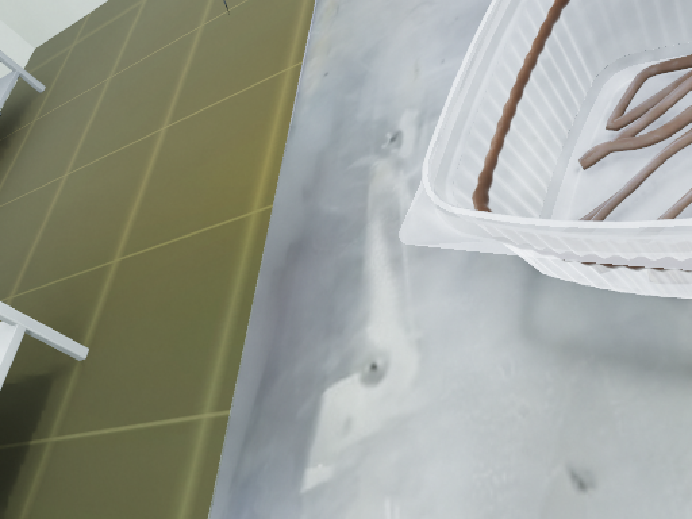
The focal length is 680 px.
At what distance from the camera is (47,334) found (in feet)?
6.29

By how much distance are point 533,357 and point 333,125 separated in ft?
0.56

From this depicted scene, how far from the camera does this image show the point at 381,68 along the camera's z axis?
0.34m

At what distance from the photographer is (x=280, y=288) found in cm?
29.1

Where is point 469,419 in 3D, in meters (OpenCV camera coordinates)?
(0.038, 0.049, 0.207)

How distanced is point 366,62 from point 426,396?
19.2 cm

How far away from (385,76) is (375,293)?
0.12m

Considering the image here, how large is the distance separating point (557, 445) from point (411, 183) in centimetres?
12.7

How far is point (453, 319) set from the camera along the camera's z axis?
230 millimetres

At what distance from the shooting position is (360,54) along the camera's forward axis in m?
0.35

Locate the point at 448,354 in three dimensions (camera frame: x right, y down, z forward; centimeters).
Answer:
(3.4, 3.1, 22.4)

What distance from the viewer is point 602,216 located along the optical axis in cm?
21.3

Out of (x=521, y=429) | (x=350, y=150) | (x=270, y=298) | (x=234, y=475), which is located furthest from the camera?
(x=350, y=150)

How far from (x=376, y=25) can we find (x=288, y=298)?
0.17 metres

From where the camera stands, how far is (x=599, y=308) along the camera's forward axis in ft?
0.66

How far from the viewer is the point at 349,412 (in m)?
0.23

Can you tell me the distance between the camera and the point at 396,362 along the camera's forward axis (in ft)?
0.77

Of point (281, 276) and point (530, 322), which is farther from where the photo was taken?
point (281, 276)

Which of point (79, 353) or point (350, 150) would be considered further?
point (79, 353)

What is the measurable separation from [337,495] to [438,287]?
0.08 meters

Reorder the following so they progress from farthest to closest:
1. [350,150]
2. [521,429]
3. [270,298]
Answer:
1. [350,150]
2. [270,298]
3. [521,429]

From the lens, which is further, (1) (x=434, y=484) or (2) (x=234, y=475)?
(2) (x=234, y=475)

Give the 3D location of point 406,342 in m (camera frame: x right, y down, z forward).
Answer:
(0.021, 0.029, 0.236)
